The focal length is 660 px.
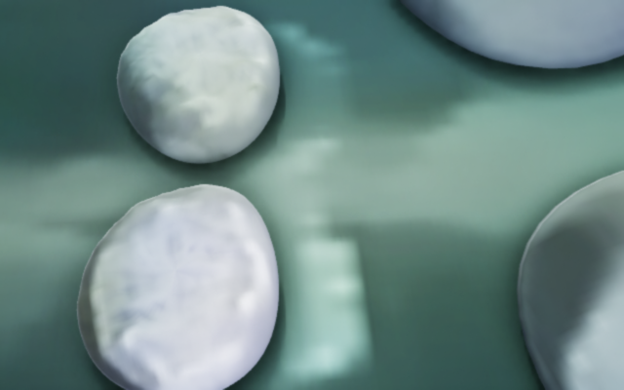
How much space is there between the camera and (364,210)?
0.764 ft

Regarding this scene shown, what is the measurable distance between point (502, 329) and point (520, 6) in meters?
0.12

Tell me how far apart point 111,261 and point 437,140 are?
0.13 meters

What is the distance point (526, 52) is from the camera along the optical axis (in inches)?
10.14

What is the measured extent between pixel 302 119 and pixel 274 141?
0.050ft

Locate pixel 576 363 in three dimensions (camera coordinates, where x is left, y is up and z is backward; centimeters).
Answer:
(-7.8, -5.0, -19.4)

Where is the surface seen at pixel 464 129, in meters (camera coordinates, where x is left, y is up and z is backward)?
(-0.059, 0.025, -0.254)

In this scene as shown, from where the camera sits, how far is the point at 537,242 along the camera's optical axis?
22.0cm

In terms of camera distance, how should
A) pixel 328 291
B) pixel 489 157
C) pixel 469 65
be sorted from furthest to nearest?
pixel 469 65, pixel 489 157, pixel 328 291

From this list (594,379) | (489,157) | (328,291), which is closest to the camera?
(594,379)

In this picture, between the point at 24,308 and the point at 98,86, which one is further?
the point at 98,86

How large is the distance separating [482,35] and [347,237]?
0.10 m

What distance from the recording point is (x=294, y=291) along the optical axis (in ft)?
0.71

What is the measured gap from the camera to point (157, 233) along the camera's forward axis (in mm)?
204

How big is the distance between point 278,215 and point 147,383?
2.84 inches

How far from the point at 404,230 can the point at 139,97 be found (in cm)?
10.4

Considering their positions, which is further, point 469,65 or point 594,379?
point 469,65

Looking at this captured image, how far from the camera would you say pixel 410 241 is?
8.96 inches

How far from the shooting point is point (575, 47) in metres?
0.26

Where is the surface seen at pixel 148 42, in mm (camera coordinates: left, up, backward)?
(61, 57, -245)

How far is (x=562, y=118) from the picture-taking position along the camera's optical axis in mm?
259

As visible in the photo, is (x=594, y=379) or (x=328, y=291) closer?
(x=594, y=379)

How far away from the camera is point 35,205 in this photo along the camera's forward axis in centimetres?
22.6
